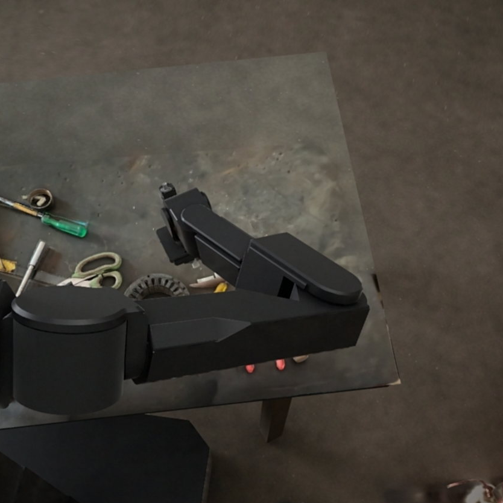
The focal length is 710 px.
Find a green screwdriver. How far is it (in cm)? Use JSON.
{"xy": [65, 224], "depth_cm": 141.0}
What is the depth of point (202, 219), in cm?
108.0
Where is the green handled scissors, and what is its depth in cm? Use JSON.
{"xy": [95, 281], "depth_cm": 136.8}
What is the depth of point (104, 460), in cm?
174.9
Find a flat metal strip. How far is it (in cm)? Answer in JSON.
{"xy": [17, 270], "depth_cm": 139.4}
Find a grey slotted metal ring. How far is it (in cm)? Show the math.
Position in the image: (166, 284)
Endpoints: (127, 288), (182, 283)
Apparent size = √((182 − 127)² + (288 − 283)²) = 55 px
True size ≈ 10.4 cm
Distance from the camera = focal length × true size / apparent size = 710 × 10.4 / 55 = 134.3 cm
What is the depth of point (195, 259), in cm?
132.2
